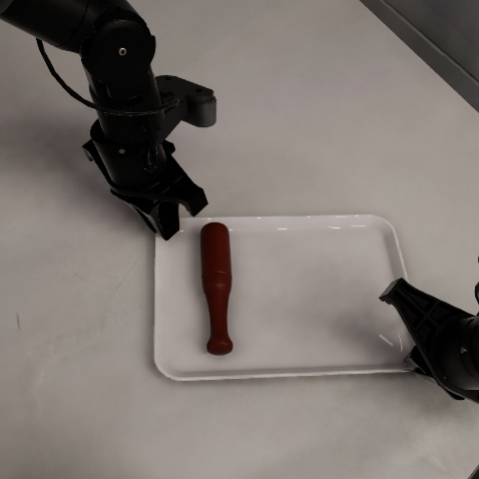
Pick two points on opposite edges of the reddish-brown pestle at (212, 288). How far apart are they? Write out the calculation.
Physical size ~ 2.8 cm
Edge pixels: (202, 289), (231, 288)
Size in pixels = sqrt((231 - 202)**2 + (289 - 288)**2) = 29 px
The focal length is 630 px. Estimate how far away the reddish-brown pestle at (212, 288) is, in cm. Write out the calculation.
Distance from the camera = focal length * physical size / size in pixels = 630 * 2.8 / 29 = 60.8 cm
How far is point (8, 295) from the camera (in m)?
0.640
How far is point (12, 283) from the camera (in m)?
0.648
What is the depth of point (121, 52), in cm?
48.7
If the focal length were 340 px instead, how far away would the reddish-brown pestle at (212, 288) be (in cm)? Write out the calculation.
Distance from the camera = focal length * physical size / size in pixels = 340 * 2.8 / 29 = 32.8 cm
